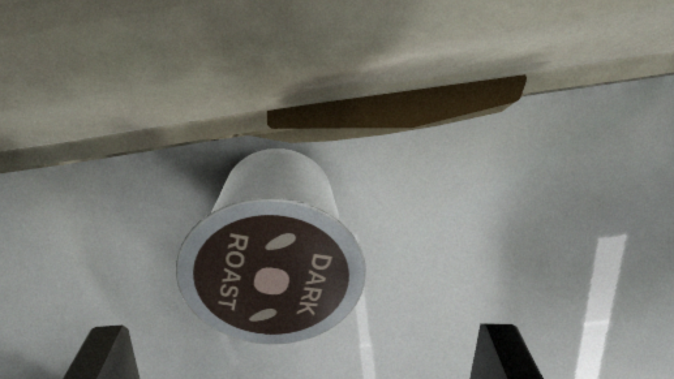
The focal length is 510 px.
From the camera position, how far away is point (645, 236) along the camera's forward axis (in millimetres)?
194

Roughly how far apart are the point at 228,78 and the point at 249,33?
1.1 cm

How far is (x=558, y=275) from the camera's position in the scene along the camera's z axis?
0.20m

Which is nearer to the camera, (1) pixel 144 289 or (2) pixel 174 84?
(2) pixel 174 84

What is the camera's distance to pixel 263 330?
14.7cm

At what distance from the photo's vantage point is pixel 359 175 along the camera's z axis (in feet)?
0.57

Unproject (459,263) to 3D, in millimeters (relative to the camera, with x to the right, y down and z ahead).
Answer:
(47, 29, 196)

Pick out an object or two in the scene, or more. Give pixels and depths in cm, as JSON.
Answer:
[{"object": "coffee pod", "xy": [304, 287], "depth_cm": 13.9}]

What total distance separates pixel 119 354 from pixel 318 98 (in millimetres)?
63

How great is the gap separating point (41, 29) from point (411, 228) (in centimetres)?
13.8

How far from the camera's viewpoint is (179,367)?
0.712ft

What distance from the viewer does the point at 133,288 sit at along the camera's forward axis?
19.3cm

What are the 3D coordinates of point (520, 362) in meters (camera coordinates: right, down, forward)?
(0.032, 0.030, 0.087)

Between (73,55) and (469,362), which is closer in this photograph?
(73,55)

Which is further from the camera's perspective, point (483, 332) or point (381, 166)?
point (381, 166)

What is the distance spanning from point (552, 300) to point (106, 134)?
0.587 feet

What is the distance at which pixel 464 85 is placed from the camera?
109 mm

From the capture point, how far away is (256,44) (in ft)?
0.25
